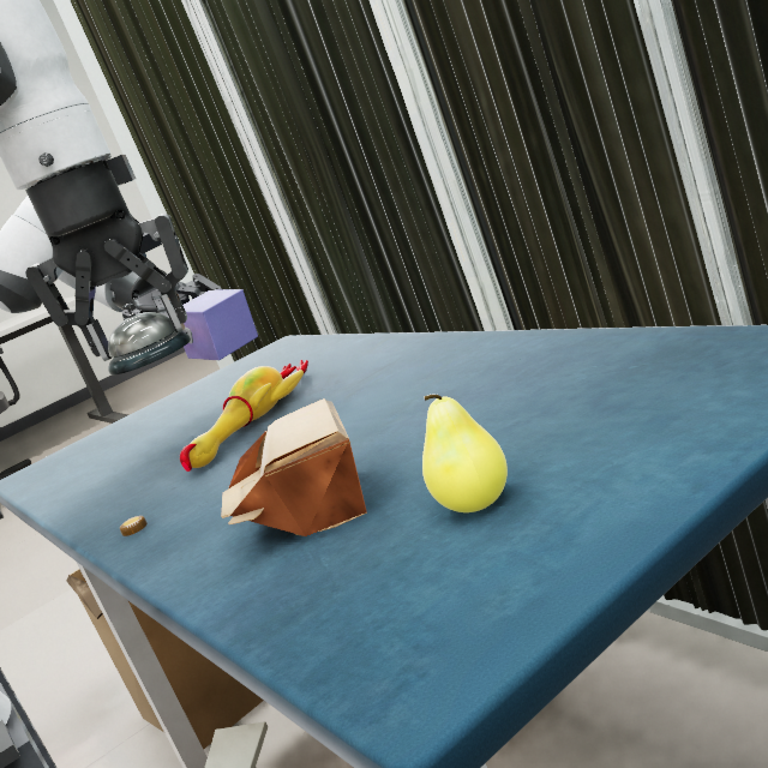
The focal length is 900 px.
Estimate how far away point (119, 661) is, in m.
1.966
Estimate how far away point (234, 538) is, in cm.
90.0
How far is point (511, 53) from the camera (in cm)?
127.8
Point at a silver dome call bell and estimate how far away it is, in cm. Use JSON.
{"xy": [149, 347], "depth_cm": 82.6}
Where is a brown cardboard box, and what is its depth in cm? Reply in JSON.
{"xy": [293, 460], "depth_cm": 80.9}
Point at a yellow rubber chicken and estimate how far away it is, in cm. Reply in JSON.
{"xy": [268, 388], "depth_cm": 127.2}
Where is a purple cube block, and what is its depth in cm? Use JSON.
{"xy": [209, 323], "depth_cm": 114.3}
